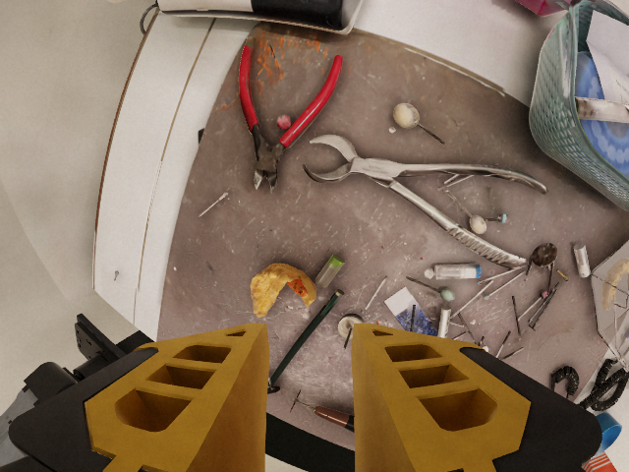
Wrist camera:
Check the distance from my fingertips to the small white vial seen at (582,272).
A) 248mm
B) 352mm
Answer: A) 248mm
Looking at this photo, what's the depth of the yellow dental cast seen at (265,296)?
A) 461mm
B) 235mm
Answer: B) 235mm
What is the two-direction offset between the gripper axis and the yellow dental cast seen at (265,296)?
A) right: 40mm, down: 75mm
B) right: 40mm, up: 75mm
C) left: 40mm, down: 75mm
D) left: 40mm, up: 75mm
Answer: C) left: 40mm, down: 75mm
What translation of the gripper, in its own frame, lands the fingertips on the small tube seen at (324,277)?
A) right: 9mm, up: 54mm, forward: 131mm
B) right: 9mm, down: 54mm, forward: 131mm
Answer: B) right: 9mm, down: 54mm, forward: 131mm
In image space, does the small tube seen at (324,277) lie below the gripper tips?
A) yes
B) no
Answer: B) no
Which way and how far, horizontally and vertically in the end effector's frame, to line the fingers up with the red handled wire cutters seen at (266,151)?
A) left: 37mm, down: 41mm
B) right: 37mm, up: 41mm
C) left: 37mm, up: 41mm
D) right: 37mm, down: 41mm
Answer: C) left: 37mm, up: 41mm
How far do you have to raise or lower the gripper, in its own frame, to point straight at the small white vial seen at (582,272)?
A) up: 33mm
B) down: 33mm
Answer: B) down: 33mm
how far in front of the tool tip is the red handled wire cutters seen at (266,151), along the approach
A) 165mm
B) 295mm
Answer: A) 165mm
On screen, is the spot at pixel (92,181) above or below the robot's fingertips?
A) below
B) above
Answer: B) above
